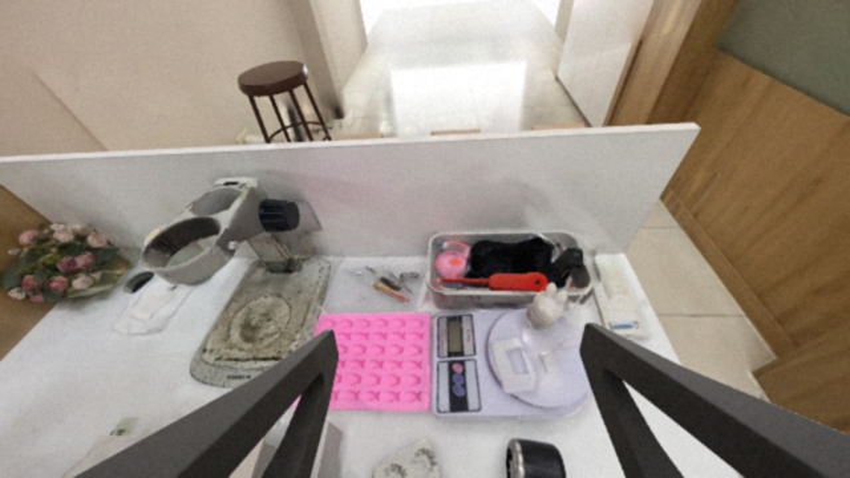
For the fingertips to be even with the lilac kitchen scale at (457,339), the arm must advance 27 cm.
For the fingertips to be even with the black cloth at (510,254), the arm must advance 37 cm.
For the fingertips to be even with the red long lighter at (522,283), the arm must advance 31 cm.
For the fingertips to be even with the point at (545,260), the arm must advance 35 cm.
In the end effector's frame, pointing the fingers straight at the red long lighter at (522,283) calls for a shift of 13 cm to the right and 18 cm down.
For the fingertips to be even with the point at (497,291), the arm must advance 29 cm.
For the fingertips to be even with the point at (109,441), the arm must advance 9 cm.
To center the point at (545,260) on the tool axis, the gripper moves 17 cm to the right and 16 cm down.
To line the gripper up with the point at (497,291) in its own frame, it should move 9 cm to the right and 18 cm down.
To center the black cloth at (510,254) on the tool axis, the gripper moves 12 cm to the right and 16 cm down.
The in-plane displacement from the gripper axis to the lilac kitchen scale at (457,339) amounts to 3 cm to the right and 25 cm down.
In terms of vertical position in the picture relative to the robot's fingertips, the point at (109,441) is further down.
